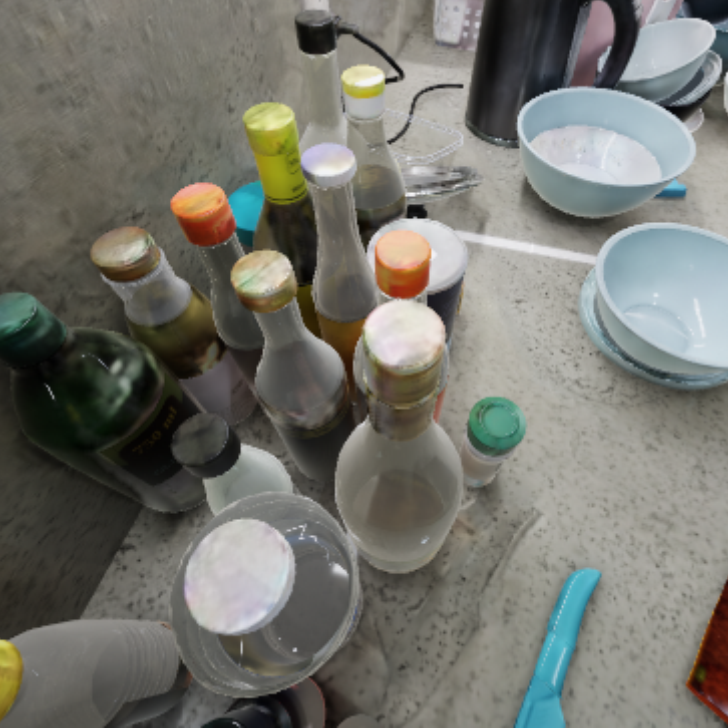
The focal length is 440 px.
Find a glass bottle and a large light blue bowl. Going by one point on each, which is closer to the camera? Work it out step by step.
Glass bottle: at (382, 476), depth ~ 21.6 cm
Large light blue bowl: at (602, 109), depth ~ 62.5 cm
Compare the depths: 21.6 < 62.5
Closer to the camera: glass bottle
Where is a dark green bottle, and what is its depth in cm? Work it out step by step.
Location: (65, 408)
Opposite edges: (60, 460), (125, 335)
Apparent size = sqrt((125 - 60)**2 + (460 - 335)**2) = 141 px
Real size ~ 8.3 cm
Depth = focal length * real size / apparent size = 440 * 8.3 / 141 = 25.9 cm
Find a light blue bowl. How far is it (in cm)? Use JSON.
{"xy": [660, 277], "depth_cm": 50.7}
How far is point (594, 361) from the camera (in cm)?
47.6
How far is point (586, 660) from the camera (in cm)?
32.9
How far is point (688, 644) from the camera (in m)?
0.335
